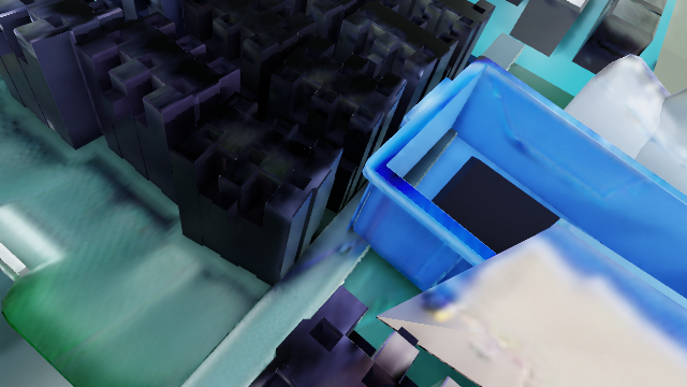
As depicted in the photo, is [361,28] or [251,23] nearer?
[251,23]

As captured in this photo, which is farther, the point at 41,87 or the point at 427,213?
the point at 41,87

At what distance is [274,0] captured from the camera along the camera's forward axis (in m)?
0.45

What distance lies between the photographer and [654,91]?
0.54m

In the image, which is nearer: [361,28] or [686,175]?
[361,28]

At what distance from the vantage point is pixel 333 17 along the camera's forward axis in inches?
18.60

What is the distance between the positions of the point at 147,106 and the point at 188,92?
0.108ft

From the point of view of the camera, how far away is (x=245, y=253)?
377mm

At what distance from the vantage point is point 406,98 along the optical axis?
467 mm

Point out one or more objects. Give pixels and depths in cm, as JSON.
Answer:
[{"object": "black housing", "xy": [242, 205], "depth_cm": 32.5}]

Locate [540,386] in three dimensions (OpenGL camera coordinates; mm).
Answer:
(132, -130, -288)

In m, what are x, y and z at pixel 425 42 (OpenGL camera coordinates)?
(0.089, 0.163, -0.462)

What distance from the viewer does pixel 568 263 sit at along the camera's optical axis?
30.3cm

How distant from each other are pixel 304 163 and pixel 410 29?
0.771ft

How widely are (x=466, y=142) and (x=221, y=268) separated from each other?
345 mm

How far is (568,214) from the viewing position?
0.52 metres

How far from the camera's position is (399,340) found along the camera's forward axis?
25.6 centimetres

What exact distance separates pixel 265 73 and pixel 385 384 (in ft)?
0.99
